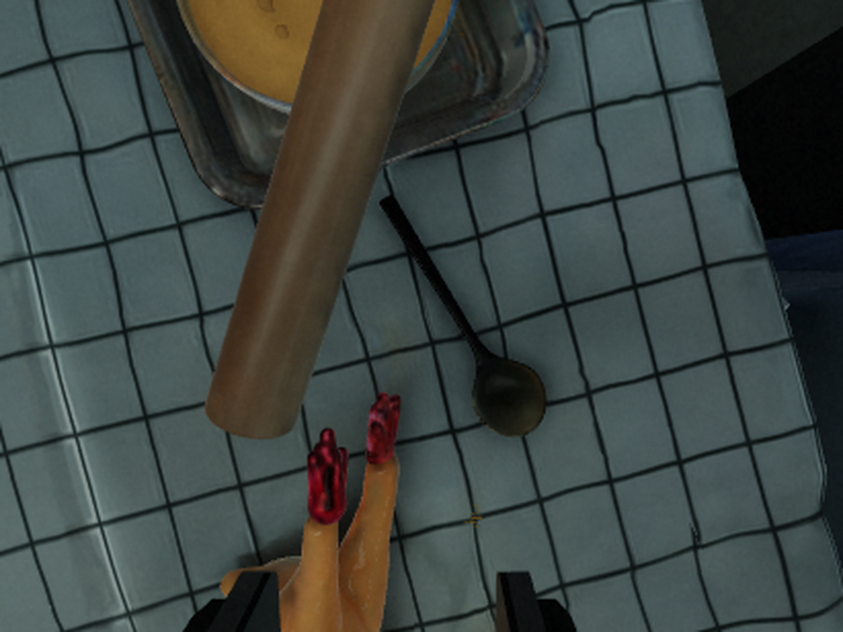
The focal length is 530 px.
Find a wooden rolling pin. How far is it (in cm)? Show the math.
Position in the image: (327, 179)
Endpoints: (283, 136), (379, 168)
Apparent size = √((379 − 283)² + (168 − 136)²) = 101 px
Actual size ≈ 2.6 cm
Depth = focal length × actual size / apparent size = 530 × 2.6 / 101 = 13.6 cm
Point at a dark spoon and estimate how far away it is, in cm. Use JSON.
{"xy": [511, 390], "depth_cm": 27.2}
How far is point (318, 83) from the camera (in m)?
0.131
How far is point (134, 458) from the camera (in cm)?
26.8
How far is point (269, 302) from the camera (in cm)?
14.0
